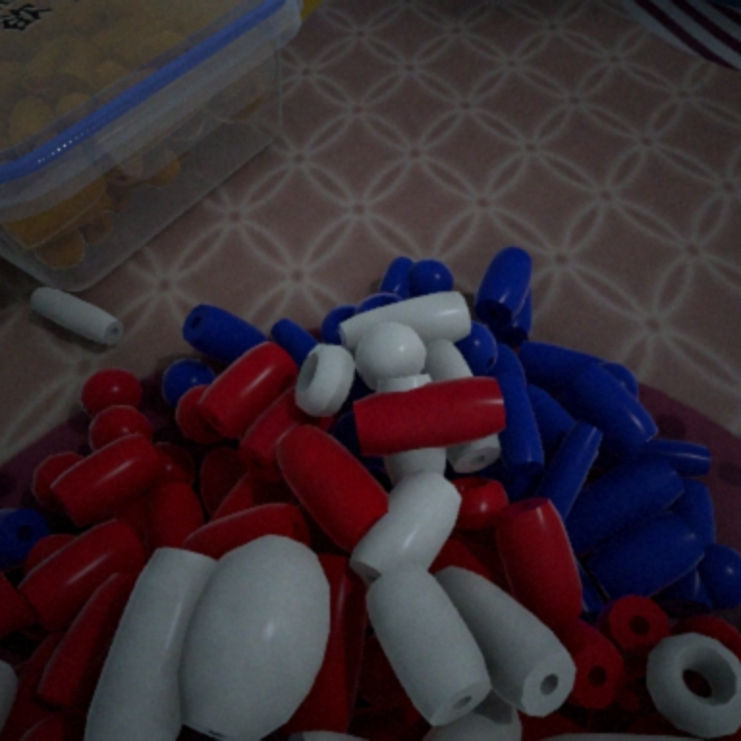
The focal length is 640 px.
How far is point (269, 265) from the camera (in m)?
0.229
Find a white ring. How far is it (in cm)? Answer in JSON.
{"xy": [323, 396], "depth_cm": 14.2}
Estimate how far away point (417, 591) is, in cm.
11.1
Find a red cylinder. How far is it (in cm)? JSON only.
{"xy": [523, 543], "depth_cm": 12.9}
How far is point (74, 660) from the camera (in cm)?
11.5
